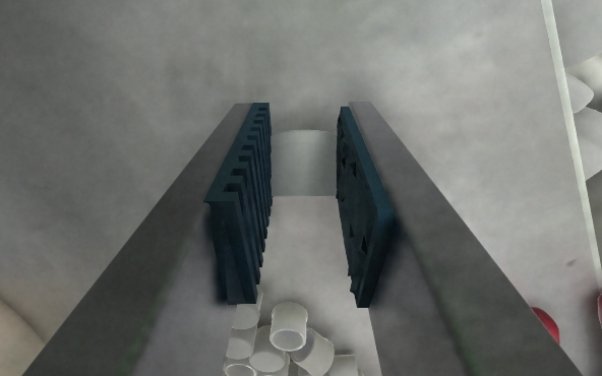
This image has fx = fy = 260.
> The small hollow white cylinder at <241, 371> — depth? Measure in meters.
Roughly 0.156 meters.
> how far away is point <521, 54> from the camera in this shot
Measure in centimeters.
About 8.8 centimeters.
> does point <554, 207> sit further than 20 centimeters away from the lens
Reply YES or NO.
NO
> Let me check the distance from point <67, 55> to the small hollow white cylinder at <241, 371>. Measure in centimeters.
18.1 centimeters or so.
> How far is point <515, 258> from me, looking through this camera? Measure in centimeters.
Somewhere near 12.6 centimeters.
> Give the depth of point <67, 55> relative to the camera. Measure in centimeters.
9.2 centimeters from the camera.
